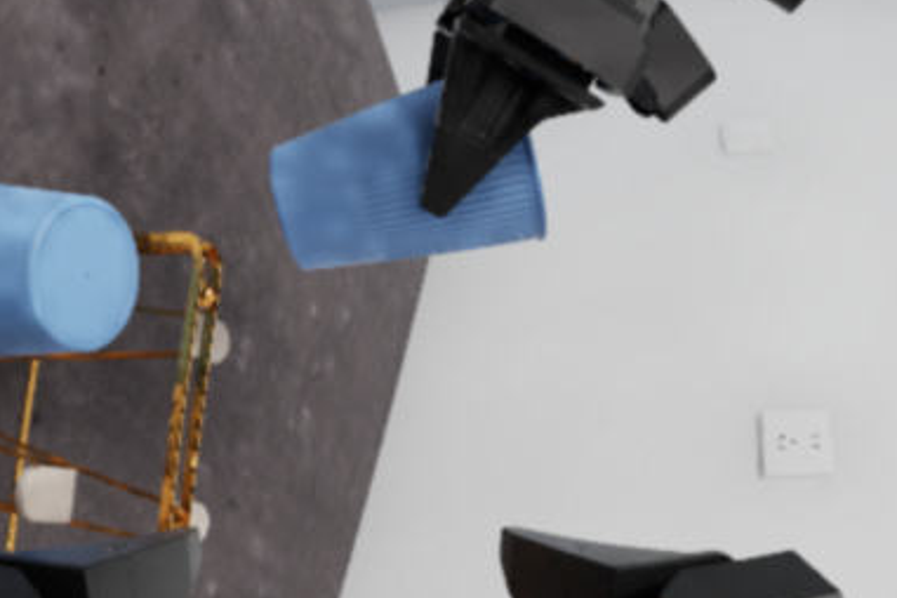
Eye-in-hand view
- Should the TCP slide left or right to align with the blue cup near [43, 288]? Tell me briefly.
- Left!
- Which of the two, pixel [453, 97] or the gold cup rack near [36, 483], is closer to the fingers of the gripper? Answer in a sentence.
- Go with the gold cup rack near [36, 483].
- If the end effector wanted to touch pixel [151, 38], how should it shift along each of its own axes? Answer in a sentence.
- It's 6.0 inches left, 8.1 inches up and 13.9 inches forward in the gripper's frame.
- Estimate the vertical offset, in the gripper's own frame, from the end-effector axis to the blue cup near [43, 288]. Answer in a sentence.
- It's 2.5 inches up in the gripper's frame.
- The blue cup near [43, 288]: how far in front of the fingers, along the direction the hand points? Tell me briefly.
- Roughly 2.0 inches.
